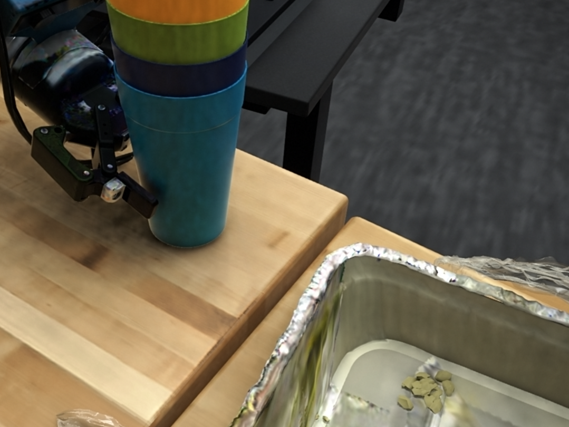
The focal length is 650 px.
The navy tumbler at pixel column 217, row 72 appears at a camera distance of 42.9cm.
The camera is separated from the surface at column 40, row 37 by 50.0cm.
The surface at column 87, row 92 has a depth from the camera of 52.6cm.
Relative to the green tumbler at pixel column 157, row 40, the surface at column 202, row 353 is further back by 6.2cm.
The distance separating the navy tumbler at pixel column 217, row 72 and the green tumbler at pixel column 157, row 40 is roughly 4.5cm.
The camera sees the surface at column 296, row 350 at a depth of 39.4cm.
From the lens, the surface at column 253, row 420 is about 35.1cm away.
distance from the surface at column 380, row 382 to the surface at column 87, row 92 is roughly 32.2cm
